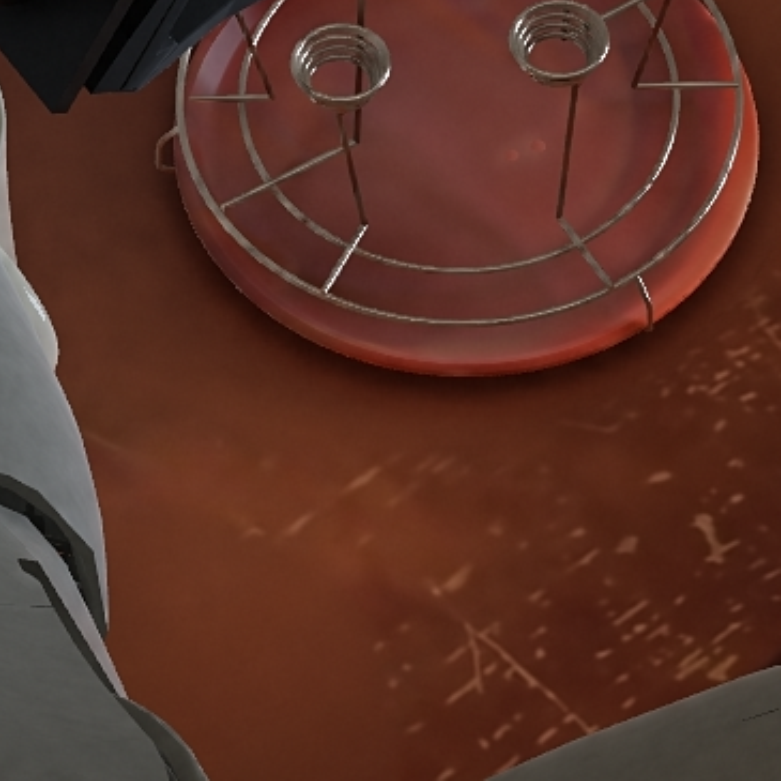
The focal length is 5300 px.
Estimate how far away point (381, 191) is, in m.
1.676
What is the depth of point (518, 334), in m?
1.639
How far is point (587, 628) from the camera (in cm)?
157.9
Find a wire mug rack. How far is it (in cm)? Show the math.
Pixel: (478, 180)
Edge pixels: (177, 85), (735, 50)
Size in pixels = sqrt((735 - 177)**2 + (85 - 50)**2) = 559 px
Actual size ~ 17.8 cm
Distance from the camera = focal length * actual size / size in pixels = 5300 * 17.8 / 559 = 168.8 cm
